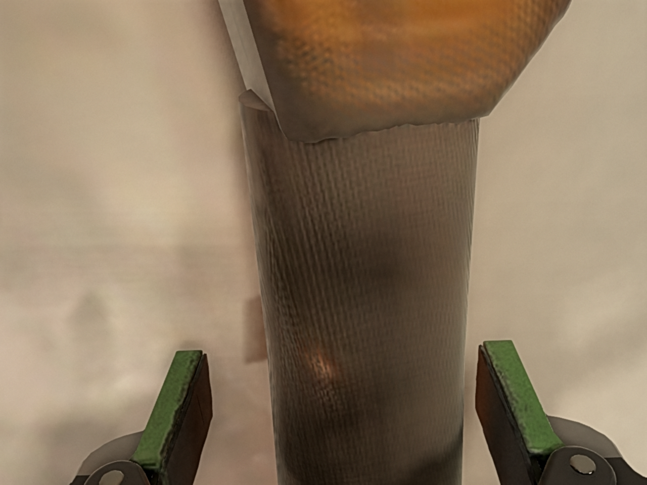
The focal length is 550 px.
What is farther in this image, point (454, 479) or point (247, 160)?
point (454, 479)

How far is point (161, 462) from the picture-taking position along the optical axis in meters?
0.112

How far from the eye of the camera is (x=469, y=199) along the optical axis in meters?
0.107

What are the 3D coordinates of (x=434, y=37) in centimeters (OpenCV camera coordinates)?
(1.7, -3.1, 8.3)

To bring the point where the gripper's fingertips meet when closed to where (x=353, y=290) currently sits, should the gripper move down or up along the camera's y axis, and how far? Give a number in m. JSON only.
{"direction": "up", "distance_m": 0.024}

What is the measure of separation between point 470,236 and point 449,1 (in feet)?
0.157

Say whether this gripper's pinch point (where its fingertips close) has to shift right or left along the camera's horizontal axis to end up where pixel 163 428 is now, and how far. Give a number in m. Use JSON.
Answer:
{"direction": "left", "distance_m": 0.040}

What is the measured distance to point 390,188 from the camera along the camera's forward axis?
0.094 metres

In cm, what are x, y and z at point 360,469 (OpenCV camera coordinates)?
(0.8, 5.0, 12.1)

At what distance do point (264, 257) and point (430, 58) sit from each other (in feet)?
0.169

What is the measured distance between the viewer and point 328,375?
4.44 inches

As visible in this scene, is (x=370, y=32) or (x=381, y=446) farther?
(x=381, y=446)

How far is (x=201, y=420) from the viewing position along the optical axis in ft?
0.467

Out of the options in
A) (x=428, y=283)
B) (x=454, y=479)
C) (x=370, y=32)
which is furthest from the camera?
(x=454, y=479)

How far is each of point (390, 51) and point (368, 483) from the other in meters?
0.092

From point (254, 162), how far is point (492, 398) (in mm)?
80

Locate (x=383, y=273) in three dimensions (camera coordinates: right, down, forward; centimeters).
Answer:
(1.1, 0.6, 10.1)

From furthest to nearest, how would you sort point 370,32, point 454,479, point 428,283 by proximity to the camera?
point 454,479, point 428,283, point 370,32

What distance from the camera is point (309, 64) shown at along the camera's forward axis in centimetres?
8.0

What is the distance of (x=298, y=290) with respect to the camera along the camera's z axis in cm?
10.7

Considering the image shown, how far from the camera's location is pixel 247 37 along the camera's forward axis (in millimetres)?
93

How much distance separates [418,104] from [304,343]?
5.3cm

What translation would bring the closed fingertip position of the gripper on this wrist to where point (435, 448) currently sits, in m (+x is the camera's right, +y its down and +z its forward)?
(0.020, 0.013, -0.033)

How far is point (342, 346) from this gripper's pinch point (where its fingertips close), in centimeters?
5.1

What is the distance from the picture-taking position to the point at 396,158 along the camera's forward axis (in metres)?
0.092

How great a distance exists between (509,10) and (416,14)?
0.050ft

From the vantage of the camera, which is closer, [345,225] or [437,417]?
[345,225]
